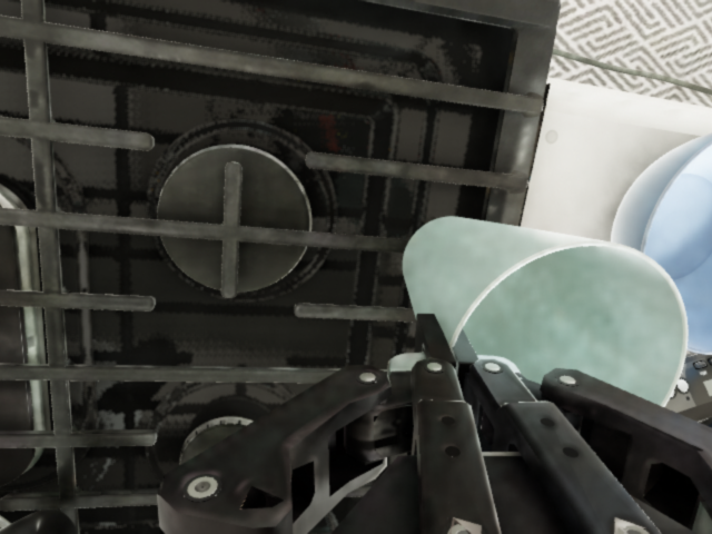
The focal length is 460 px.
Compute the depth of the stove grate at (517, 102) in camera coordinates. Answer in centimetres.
29.6
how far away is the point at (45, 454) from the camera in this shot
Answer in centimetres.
38.5
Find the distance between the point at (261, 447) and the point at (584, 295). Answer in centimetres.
16.0
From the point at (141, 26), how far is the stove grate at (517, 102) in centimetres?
24.6
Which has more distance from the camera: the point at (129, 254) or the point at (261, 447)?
point at (129, 254)
